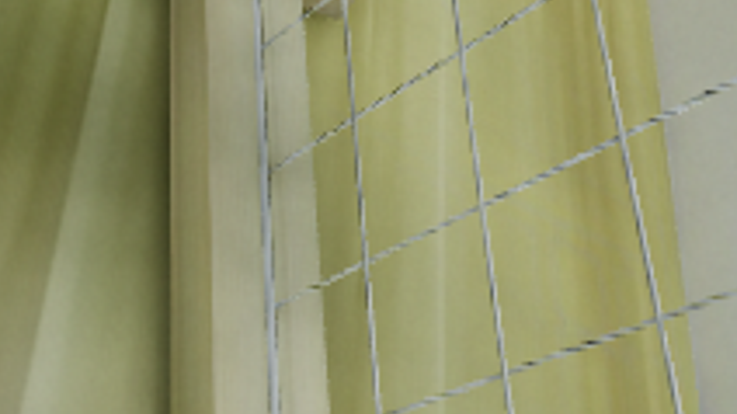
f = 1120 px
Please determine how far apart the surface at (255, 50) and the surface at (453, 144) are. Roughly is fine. 14 centimetres.
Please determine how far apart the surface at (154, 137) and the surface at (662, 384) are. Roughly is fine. 30 centimetres.
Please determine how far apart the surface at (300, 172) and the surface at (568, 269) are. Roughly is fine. 19 centimetres.
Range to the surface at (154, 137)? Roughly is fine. 41 centimetres.
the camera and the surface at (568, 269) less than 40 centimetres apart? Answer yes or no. No.
